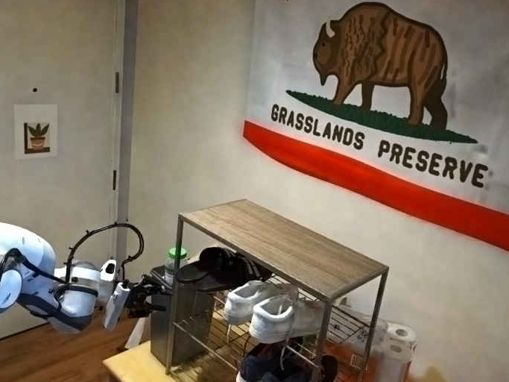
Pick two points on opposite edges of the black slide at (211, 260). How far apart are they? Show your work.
Real size ≈ 21.9 cm
Edge pixels: (175, 276), (233, 252)
Size in the image = √((233 − 175)² + (276 − 252)²) = 63 px
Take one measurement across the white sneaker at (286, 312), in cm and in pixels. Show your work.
Real size ≈ 12.6 cm
Edge pixels: (282, 293), (291, 337)
Size in the image = √((291 − 282)² + (337 − 293)²) = 45 px
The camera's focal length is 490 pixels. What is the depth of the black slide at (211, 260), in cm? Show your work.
Depth = focal length × real size ÷ size in the image = 490 × 21.9 ÷ 63 = 170.3 cm
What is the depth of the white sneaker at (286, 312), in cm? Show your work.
Depth = focal length × real size ÷ size in the image = 490 × 12.6 ÷ 45 = 137.2 cm
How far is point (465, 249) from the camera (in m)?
1.721
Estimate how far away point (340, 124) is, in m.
1.991
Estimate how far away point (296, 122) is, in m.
2.146
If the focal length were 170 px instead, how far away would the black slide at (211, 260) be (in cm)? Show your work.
Depth = focal length × real size ÷ size in the image = 170 × 21.9 ÷ 63 = 59.1 cm
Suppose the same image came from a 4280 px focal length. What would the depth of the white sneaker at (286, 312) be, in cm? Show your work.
Depth = focal length × real size ÷ size in the image = 4280 × 12.6 ÷ 45 = 1198.4 cm
